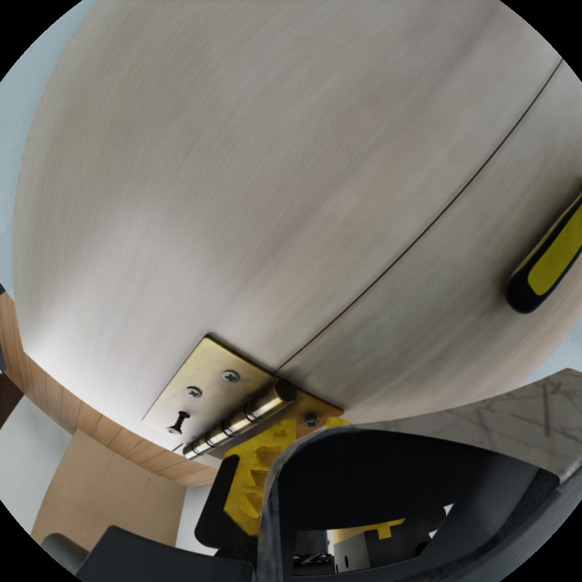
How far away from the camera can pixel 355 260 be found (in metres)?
0.07

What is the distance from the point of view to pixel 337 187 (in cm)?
6.4

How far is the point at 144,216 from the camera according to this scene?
67mm

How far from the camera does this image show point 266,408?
92 millimetres

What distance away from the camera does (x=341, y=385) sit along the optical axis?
0.10 m

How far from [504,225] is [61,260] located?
17.8 cm

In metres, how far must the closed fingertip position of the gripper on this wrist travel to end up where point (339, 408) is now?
0.01

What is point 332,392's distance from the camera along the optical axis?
0.341ft

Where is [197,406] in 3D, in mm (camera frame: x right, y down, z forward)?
(-47, 58, 108)

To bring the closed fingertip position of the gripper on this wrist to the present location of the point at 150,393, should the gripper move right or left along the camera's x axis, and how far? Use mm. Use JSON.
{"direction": "left", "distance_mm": 84}

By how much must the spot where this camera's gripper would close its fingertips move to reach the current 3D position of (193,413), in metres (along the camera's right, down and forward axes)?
(-0.060, 0.002, 0.006)

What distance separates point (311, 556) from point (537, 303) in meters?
0.44

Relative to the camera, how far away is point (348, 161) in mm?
60

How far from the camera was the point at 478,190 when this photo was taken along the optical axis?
6.1cm

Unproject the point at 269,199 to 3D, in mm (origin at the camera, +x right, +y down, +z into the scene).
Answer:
(-6, -25, 66)

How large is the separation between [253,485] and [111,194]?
114 mm

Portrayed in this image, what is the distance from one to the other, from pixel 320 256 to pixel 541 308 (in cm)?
13.0

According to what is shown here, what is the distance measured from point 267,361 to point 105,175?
3.58 inches

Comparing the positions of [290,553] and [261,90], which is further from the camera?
[261,90]

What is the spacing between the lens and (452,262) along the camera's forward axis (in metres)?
0.07

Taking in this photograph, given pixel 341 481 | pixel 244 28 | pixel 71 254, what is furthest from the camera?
pixel 71 254

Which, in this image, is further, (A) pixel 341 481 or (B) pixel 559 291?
(B) pixel 559 291

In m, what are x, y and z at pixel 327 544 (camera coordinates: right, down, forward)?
(0.060, 0.415, 0.247)

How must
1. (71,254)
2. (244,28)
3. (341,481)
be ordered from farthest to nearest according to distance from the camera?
(71,254), (244,28), (341,481)

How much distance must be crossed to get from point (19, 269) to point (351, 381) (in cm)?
18.1

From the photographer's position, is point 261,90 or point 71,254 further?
point 71,254
